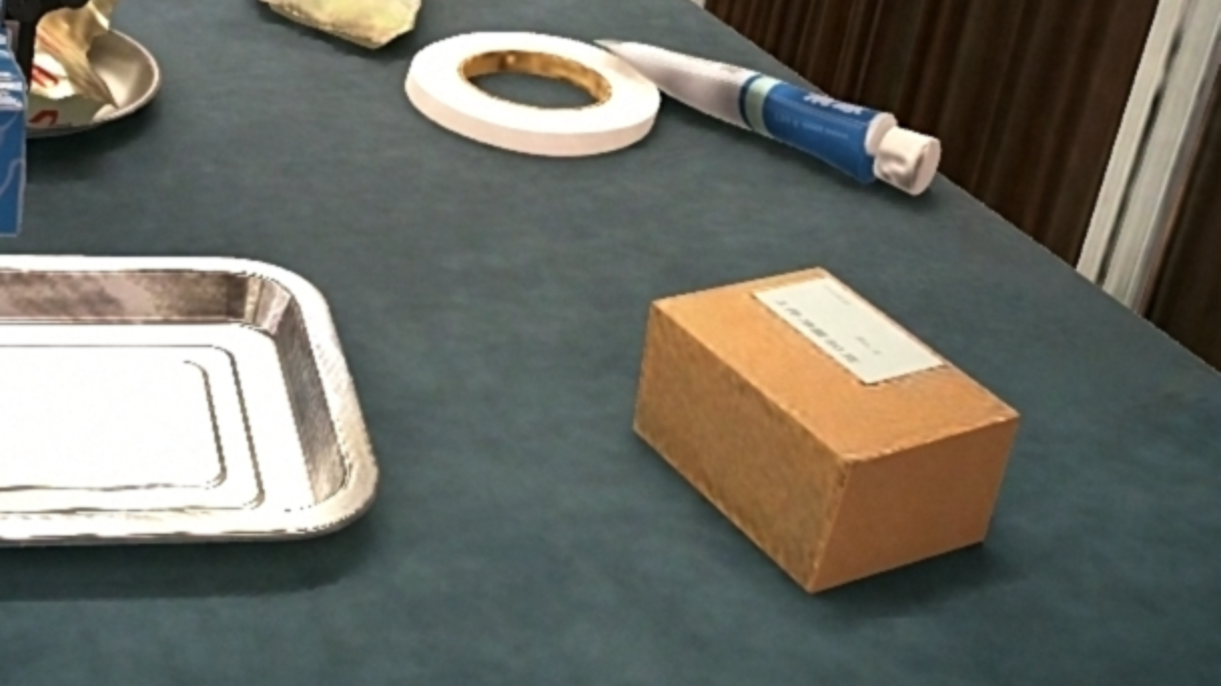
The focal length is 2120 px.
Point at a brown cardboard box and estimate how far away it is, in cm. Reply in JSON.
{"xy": [823, 484], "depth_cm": 72.9}
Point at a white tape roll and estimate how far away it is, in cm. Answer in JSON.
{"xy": [528, 131], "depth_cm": 102.6}
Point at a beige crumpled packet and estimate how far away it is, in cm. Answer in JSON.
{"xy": [375, 1], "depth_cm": 112.2}
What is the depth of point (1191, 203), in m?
1.035
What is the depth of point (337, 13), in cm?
112.0
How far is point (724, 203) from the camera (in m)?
1.011
